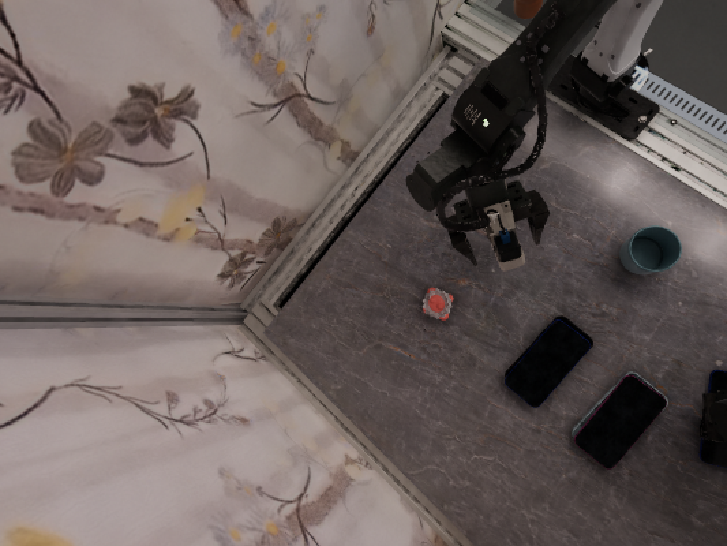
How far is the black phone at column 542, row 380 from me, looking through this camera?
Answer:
76.4 centimeters.
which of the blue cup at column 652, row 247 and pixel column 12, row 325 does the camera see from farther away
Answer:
The blue cup at column 652, row 247.
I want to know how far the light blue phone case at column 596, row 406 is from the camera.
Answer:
74.4 centimeters.
